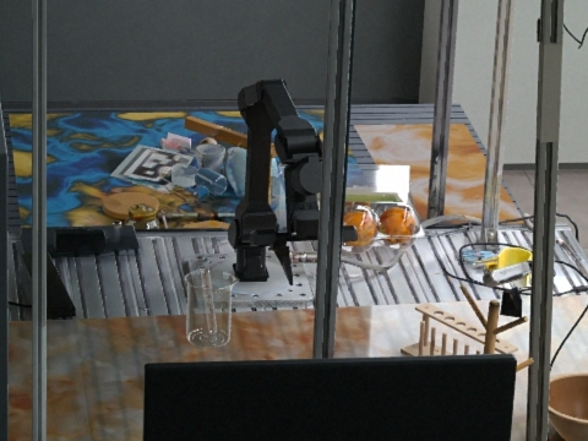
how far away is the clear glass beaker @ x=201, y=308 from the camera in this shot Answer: 4.61 m
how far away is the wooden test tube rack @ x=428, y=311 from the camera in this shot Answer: 4.63 m
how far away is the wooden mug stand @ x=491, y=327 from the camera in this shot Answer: 4.03 m
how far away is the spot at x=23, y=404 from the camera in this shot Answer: 4.41 m
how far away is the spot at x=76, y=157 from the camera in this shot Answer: 5.75 m
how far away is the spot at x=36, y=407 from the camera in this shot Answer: 4.10 m
